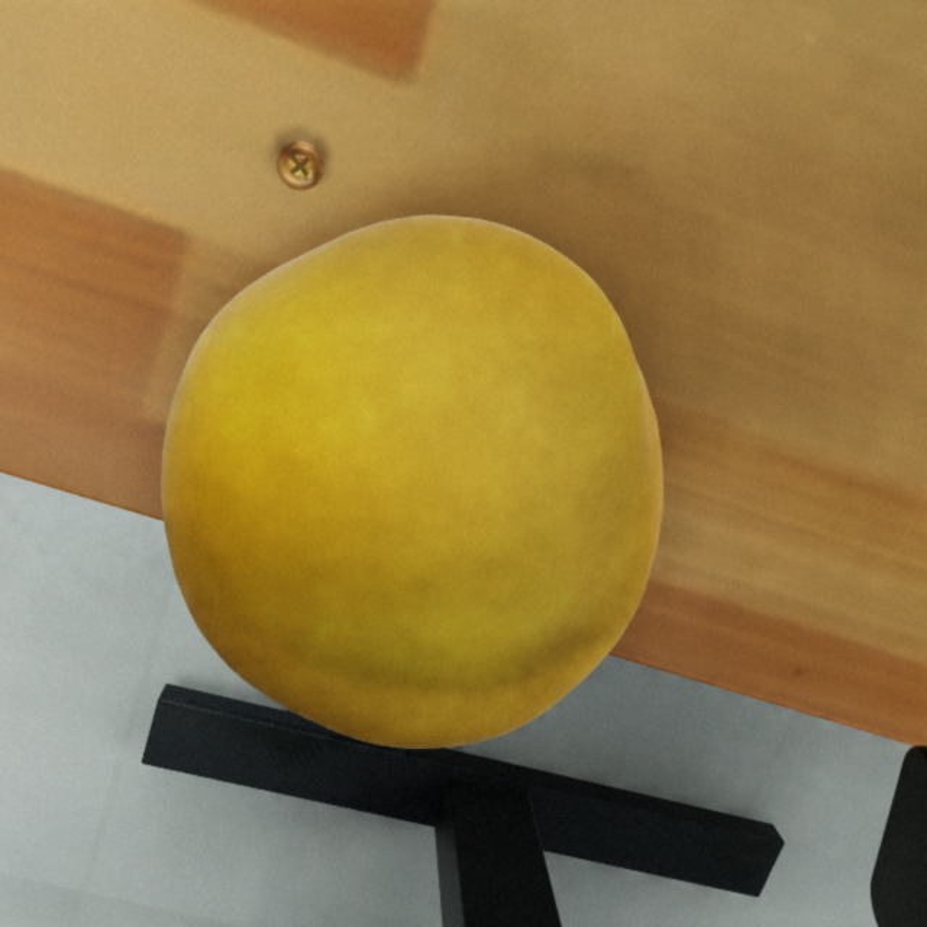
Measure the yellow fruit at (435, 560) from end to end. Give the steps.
Actual span ≈ 5.9 cm
Edge pixels: (335, 239), (491, 738)
Apparent span = √((491 - 335)² + (738 - 239)²) = 523 px
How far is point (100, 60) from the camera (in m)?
0.123
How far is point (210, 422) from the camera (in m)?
0.088
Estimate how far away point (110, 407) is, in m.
0.135
